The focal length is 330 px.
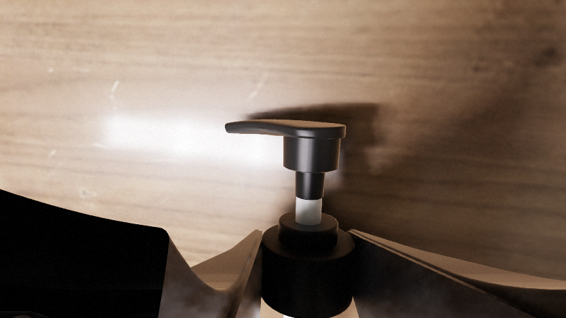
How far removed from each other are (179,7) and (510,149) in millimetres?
122

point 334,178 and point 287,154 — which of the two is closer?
point 287,154

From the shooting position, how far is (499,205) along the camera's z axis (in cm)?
11.6

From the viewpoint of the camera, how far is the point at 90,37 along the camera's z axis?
12.6cm

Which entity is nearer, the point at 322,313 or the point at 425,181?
the point at 322,313

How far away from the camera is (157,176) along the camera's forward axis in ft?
0.441

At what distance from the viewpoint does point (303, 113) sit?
0.119 m

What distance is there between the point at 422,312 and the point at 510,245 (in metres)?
0.074

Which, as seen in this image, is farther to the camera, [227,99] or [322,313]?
[227,99]

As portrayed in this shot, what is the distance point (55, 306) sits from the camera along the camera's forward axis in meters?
0.033

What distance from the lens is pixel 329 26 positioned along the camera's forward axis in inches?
4.40

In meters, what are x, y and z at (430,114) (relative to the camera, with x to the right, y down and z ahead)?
(0.048, -0.015, 0.113)

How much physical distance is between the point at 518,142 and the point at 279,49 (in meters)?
0.083

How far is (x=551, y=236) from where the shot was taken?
0.380 ft

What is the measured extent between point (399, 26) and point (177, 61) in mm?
77

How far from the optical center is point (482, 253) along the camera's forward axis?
12.1 centimetres

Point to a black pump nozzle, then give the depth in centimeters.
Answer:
(321, 283), 9.4 centimeters

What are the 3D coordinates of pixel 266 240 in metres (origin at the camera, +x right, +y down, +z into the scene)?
(-0.005, 0.026, 0.104)
